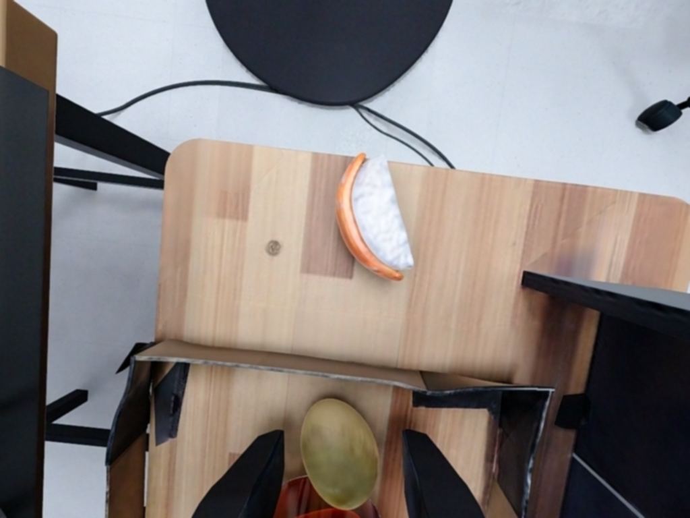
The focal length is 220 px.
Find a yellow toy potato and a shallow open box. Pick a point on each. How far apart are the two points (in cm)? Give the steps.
Yellow toy potato: at (335, 445), depth ≈ 9.7 cm
Shallow open box: at (521, 414), depth ≈ 11.4 cm
Difference in the image plane ≈ 9.4 cm
Depth difference = 11.4 - 9.7 = 1.7 cm
Distance = sqrt(difference in the image plane^2 + depth difference^2) = sqrt(9.4^2 + 1.7^2) = 9.6 cm
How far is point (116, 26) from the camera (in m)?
0.608
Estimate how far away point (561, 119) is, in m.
0.630
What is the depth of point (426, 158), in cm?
63.5
